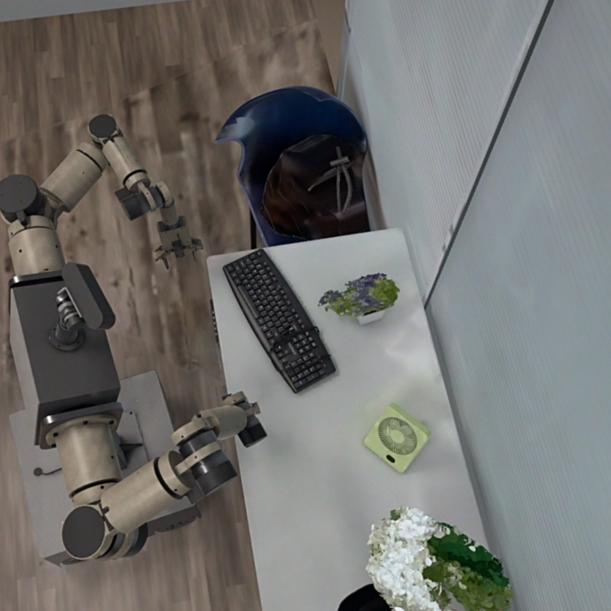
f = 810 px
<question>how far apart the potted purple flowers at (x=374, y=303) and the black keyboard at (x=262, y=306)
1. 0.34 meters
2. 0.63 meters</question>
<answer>1</answer>
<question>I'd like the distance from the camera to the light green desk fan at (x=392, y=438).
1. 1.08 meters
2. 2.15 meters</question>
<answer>2</answer>
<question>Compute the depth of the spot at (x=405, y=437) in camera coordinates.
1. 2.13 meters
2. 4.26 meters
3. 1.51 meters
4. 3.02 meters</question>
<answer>1</answer>
